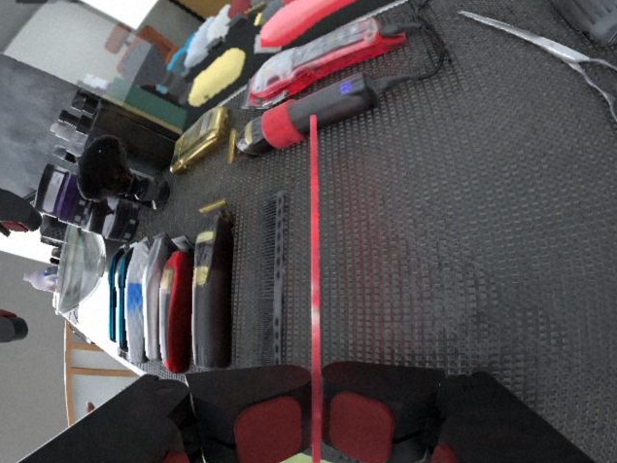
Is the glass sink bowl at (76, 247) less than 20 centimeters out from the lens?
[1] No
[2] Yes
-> [1] No
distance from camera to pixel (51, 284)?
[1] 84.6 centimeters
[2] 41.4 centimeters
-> [1] 84.6 centimeters
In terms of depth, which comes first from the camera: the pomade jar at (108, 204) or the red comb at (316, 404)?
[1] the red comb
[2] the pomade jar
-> [1] the red comb
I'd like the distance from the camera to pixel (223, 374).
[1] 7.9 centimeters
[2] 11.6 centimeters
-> [2] 11.6 centimeters
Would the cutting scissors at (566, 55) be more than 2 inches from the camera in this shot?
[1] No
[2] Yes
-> [2] Yes
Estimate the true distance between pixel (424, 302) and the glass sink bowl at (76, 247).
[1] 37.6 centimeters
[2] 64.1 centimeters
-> [2] 64.1 centimeters
